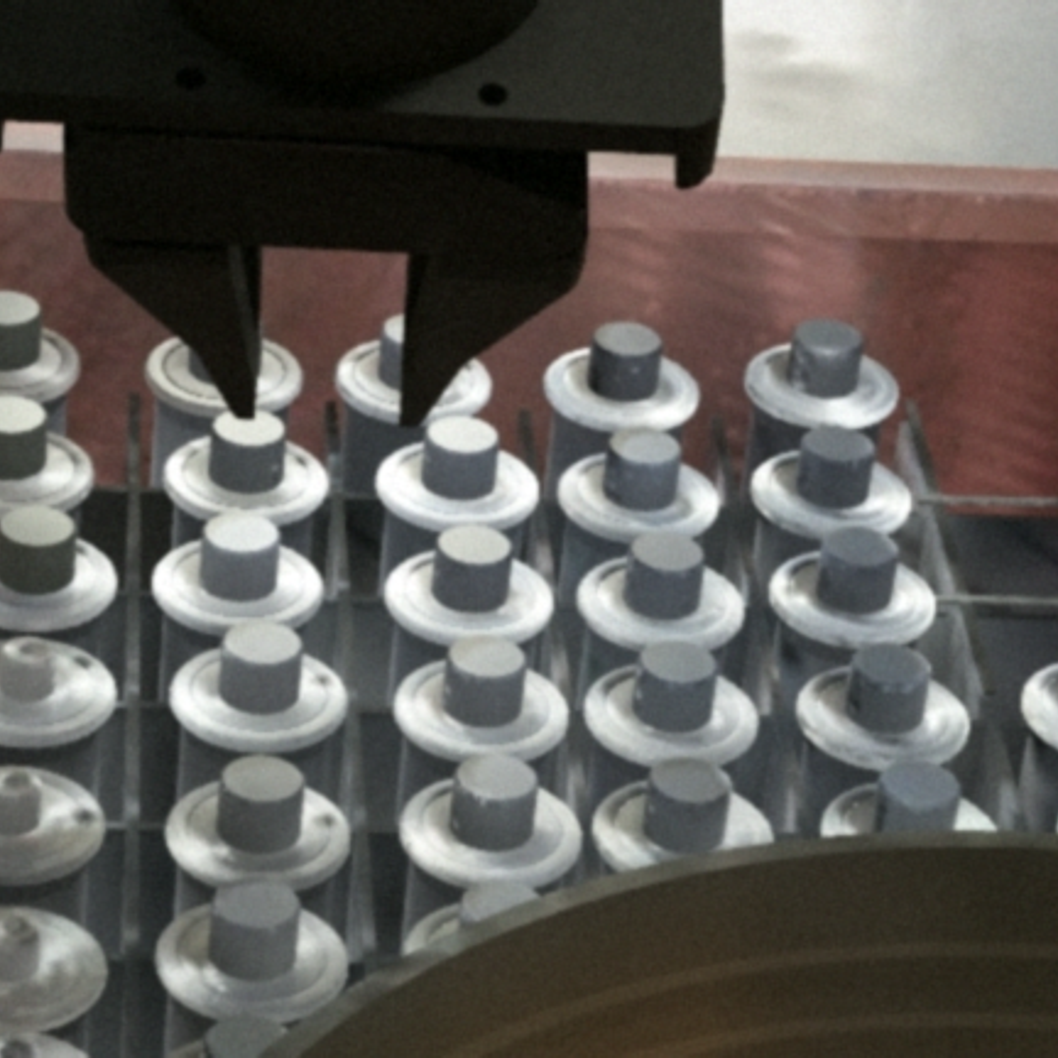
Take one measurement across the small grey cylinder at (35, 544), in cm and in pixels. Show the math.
Physical size ≈ 1.7 cm
Endpoints: (35, 507), (35, 595)
Size in pixels = 595 - 507 = 88 px
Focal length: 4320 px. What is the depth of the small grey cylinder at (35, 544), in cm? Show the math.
Depth = focal length · physical size / size in pixels = 4320 · 1.7 / 88 = 83.5 cm
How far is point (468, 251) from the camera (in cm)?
59.2
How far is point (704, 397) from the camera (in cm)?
94.1
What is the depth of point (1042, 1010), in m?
0.481
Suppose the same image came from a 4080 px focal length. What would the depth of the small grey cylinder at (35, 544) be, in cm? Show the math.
Depth = focal length · physical size / size in pixels = 4080 · 1.7 / 88 = 78.8 cm
